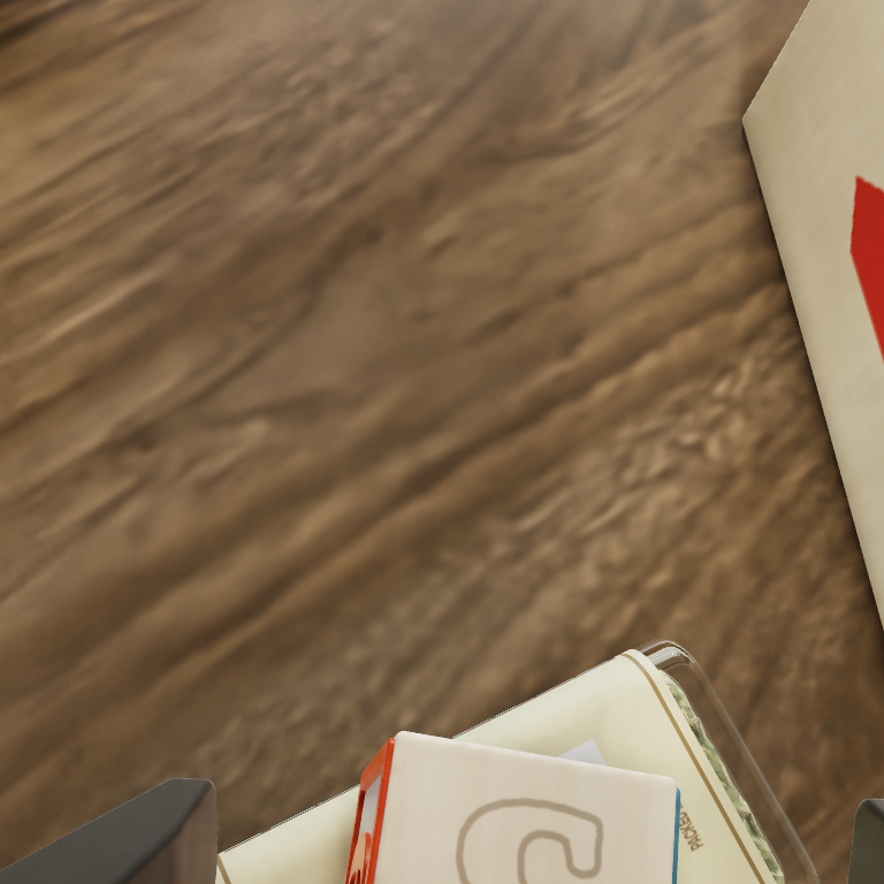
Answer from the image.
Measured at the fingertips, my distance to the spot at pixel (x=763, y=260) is 16.1 centimeters.
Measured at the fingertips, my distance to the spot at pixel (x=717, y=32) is 20.9 centimeters.
